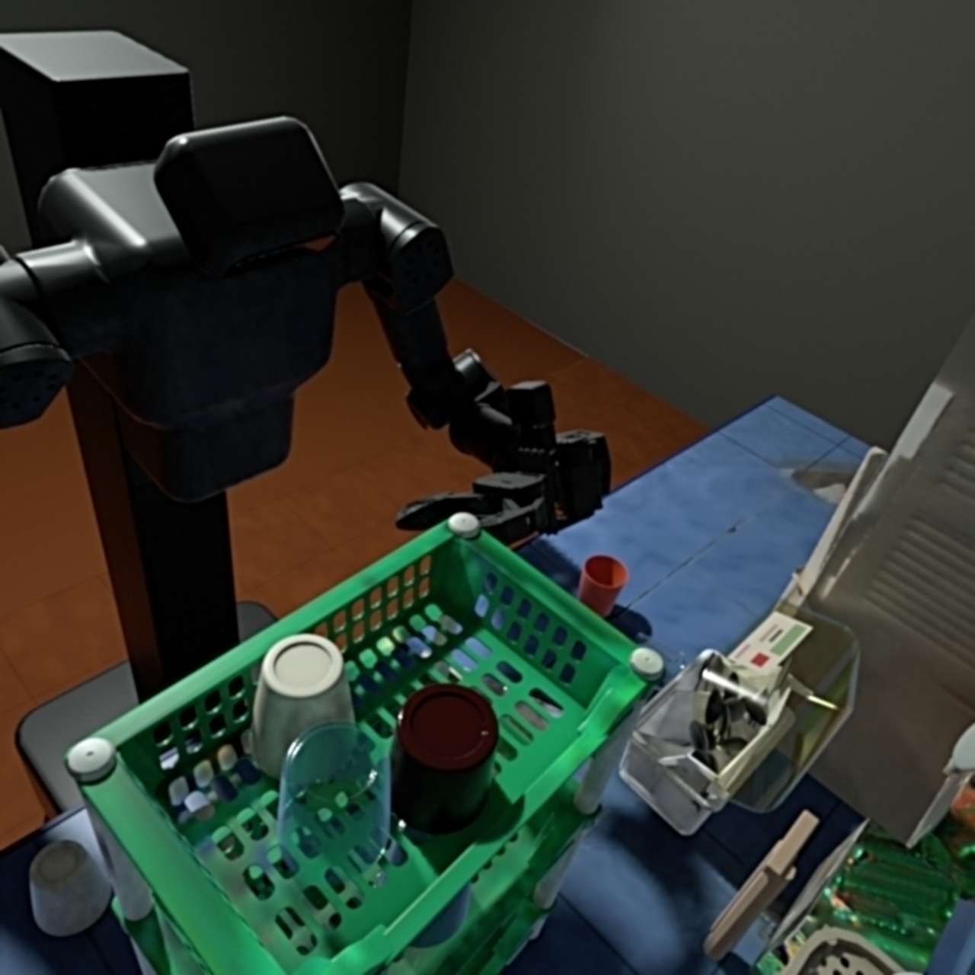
**Question:** Would you mind estimating how wide the clear glass seen at (336, 822) is in cm?
**Answer:** 6.5 centimeters

**Question:** Let me know the length of the clear glass seen at (336, 822). (in cm)
**Answer:** 10.1 centimeters

